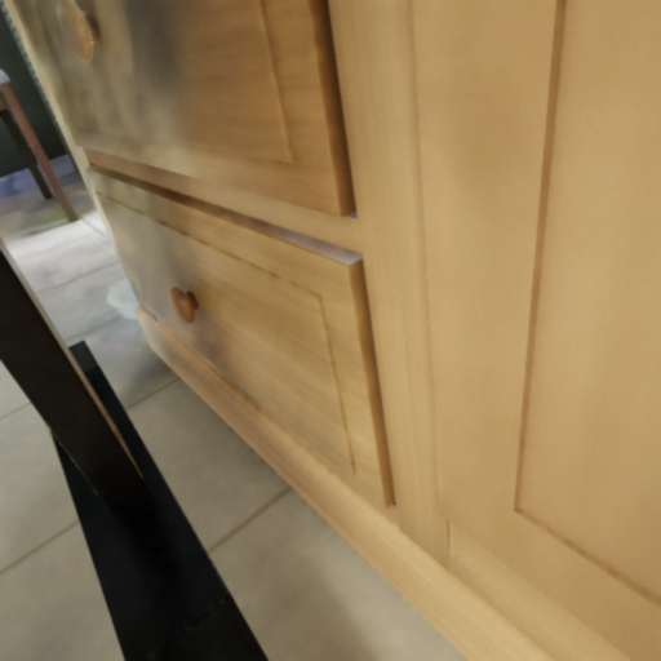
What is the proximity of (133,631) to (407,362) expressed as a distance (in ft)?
0.856

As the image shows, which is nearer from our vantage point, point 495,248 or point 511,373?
point 495,248

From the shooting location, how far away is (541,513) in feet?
0.804

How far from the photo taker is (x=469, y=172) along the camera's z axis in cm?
17.7

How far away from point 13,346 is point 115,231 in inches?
14.41

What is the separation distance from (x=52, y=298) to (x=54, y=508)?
2.260 feet

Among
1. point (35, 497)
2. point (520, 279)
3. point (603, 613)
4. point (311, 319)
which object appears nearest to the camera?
point (520, 279)

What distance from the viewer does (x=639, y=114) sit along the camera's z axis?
5.18 inches

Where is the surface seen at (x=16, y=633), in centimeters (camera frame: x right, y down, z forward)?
(-32.2, 31.0, 48.8)

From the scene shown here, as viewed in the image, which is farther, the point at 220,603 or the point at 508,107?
the point at 220,603

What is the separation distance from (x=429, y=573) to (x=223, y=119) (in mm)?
362

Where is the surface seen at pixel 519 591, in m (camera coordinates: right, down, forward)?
(0.120, 0.166, 0.302)

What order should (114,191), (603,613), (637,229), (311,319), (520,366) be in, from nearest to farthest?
(637,229) < (520,366) < (603,613) < (311,319) < (114,191)

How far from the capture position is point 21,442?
73.2cm

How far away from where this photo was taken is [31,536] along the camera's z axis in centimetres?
58.4

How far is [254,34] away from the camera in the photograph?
0.222 metres

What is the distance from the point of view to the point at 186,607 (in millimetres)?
329

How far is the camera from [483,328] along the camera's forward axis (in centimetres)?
21.0

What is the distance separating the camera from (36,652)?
1.536ft

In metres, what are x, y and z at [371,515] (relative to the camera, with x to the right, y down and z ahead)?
(0.036, 0.165, 0.425)

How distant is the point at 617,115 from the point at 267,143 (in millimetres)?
172

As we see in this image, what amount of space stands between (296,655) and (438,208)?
16.54 inches

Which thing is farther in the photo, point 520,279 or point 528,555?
point 528,555
